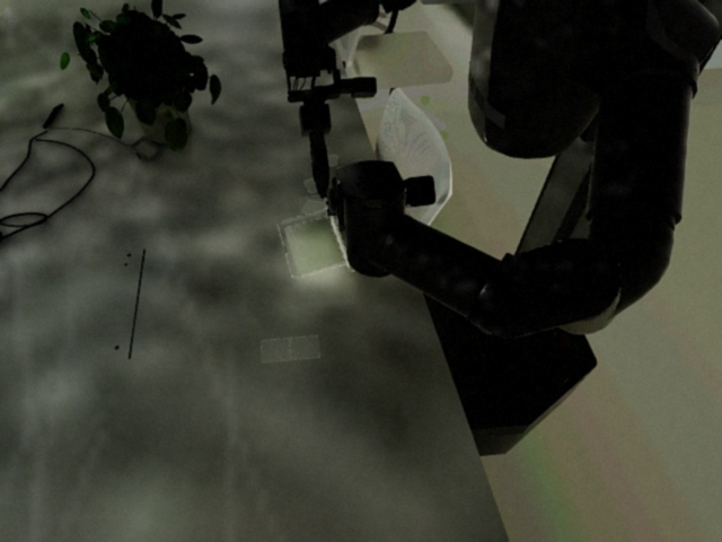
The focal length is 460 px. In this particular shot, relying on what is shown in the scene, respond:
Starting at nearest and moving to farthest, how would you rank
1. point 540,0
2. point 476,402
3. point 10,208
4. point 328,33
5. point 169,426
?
1. point 540,0
2. point 169,426
3. point 328,33
4. point 10,208
5. point 476,402

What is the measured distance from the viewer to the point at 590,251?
1.363 feet

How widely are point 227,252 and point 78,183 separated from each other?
18.24 inches

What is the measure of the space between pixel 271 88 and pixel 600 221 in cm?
124.5

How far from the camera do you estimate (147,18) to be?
117.8 cm

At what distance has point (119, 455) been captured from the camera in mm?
739

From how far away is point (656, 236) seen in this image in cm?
43.1

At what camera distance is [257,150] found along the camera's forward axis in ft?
4.123

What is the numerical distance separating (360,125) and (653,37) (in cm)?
97.1

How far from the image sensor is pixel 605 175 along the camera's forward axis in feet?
1.521

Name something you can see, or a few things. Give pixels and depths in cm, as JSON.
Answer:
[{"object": "green potted plant", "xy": [148, 80], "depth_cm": 110.2}, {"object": "clear long divider", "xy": [310, 344], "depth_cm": 87.5}]

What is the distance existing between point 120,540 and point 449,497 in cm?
48.4

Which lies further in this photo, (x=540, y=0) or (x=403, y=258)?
(x=540, y=0)

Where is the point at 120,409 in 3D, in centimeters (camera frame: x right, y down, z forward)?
(-40.8, 23.4, 78.8)

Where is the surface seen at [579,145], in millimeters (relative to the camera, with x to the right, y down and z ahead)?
(429, -247, 914)

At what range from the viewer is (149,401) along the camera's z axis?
798mm

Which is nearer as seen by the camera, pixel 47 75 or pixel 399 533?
pixel 399 533

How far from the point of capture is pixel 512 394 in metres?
1.306
